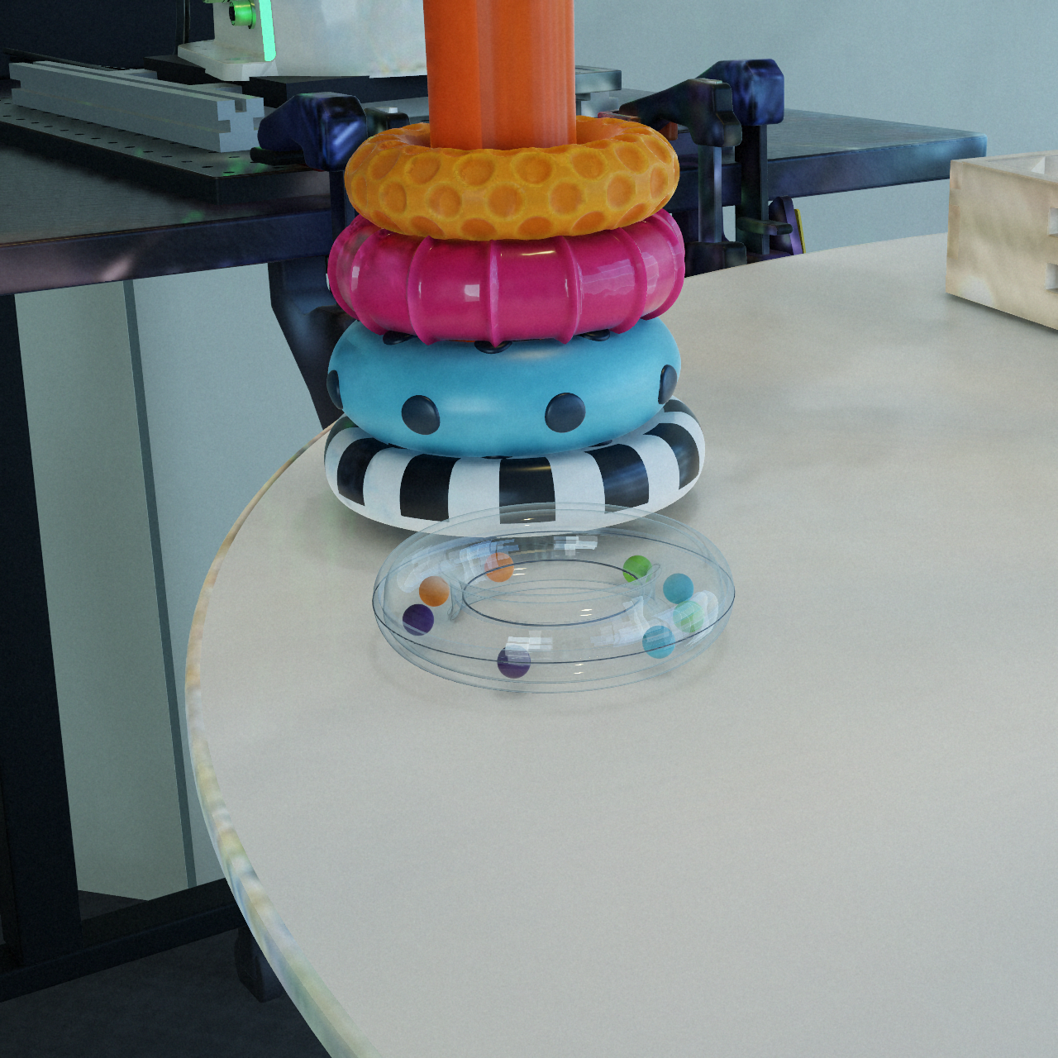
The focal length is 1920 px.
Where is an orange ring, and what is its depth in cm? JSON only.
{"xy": [612, 197], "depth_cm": 48.1}
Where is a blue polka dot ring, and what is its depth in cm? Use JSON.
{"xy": [455, 407], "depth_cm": 48.6}
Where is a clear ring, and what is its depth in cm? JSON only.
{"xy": [450, 607], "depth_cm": 41.6}
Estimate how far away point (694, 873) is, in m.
0.344
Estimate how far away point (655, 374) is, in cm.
50.4
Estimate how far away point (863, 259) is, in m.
0.848
